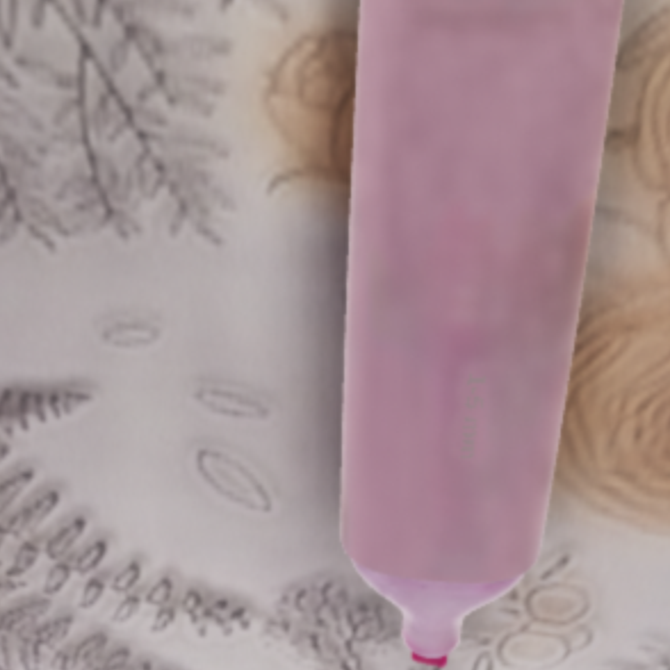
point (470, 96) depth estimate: 6.0 in
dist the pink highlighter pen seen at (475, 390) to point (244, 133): 1.4 in
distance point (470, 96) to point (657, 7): 0.9 in
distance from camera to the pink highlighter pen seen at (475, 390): 7.0 in
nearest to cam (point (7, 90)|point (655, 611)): point (7, 90)
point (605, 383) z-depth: 7.8 in
